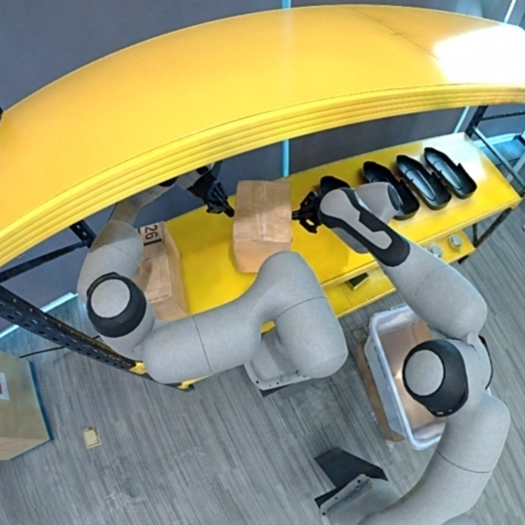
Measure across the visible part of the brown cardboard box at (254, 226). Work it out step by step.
Real span ≈ 16.6 cm
Endpoints: (233, 226), (291, 226)
Span in pixels = 291 − 233 = 58 px
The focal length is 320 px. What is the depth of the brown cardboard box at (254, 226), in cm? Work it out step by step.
Distance = focal length × real span / span in pixels = 320 × 16.6 / 58 = 91.6 cm
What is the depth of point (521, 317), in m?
1.846
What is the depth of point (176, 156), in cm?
36.9
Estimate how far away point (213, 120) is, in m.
0.372
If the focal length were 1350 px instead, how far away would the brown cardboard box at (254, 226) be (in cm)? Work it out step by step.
Distance = focal length × real span / span in pixels = 1350 × 16.6 / 58 = 386.4 cm
